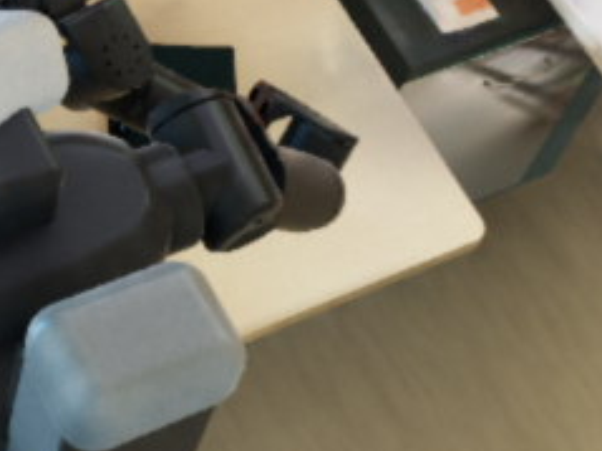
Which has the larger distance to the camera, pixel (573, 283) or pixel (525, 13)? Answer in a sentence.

Looking at pixel (573, 283) and pixel (525, 13), the one further back is pixel (573, 283).

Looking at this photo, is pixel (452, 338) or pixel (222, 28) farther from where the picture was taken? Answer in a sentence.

Depth comparison of pixel (452, 338) and pixel (222, 28): the farther is pixel (452, 338).

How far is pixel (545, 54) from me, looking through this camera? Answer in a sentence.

The depth at pixel (545, 54) is 2.94 metres.

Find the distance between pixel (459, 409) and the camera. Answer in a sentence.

Seen from the camera, pixel (459, 409) lies at a depth of 3.17 metres.

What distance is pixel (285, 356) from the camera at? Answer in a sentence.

In this image, the depth of pixel (285, 356) is roughly 3.15 metres.

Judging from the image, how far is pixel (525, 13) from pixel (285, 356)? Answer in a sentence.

The direct distance between pixel (525, 13) and pixel (285, 356) works out to 0.72 metres.

